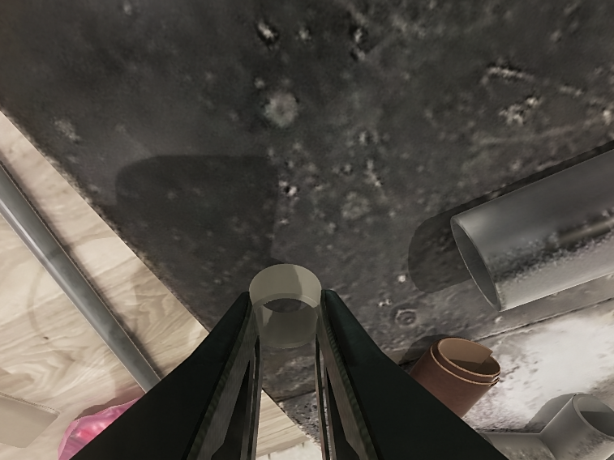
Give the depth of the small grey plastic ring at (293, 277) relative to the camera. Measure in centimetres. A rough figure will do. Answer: Estimated at 9cm.
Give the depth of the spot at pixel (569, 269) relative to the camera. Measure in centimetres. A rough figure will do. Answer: Estimated at 9cm.
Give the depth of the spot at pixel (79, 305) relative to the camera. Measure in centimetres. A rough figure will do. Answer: Estimated at 42cm.
